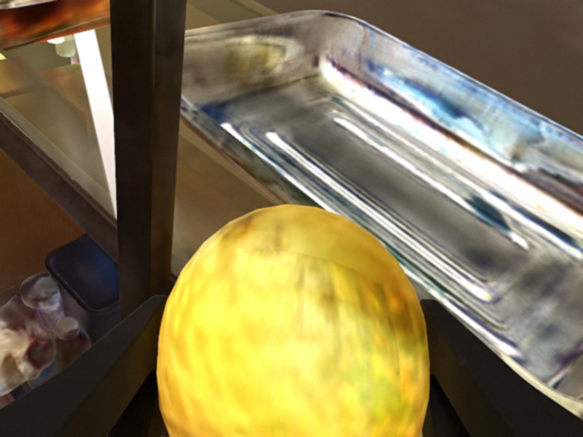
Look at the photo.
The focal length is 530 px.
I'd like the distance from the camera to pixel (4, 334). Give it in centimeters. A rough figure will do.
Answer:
about 48 centimeters
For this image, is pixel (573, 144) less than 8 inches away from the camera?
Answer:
no
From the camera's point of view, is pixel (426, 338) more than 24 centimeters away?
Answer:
no
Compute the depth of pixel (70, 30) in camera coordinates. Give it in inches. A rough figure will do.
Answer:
about 15 inches
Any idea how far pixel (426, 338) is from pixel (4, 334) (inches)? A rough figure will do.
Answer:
about 19 inches
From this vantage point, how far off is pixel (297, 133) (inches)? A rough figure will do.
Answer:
about 13 inches
